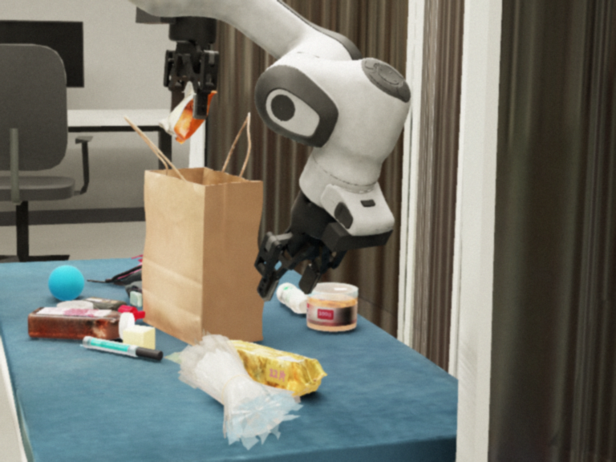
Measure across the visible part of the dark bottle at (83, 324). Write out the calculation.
Actual size ≈ 14.2 cm
Endpoints: (27, 321), (118, 326)
Size in the image = √((118 − 27)² + (326 − 321)²) = 91 px
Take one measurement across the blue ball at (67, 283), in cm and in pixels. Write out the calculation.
Actual size ≈ 6.2 cm
Endpoints: (48, 283), (84, 283)
Size in the image = 84 − 48 = 36 px
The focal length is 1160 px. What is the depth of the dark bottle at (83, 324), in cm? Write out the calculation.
Depth = focal length × actual size ÷ size in the image = 1160 × 14.2 ÷ 91 = 181.0 cm
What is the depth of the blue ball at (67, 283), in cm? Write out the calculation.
Depth = focal length × actual size ÷ size in the image = 1160 × 6.2 ÷ 36 = 199.8 cm
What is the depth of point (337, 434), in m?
1.39
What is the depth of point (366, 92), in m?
1.33
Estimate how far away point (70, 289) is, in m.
2.02
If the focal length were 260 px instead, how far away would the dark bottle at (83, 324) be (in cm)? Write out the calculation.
Depth = focal length × actual size ÷ size in the image = 260 × 14.2 ÷ 91 = 40.6 cm
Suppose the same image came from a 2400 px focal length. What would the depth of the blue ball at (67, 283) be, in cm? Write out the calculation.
Depth = focal length × actual size ÷ size in the image = 2400 × 6.2 ÷ 36 = 413.3 cm
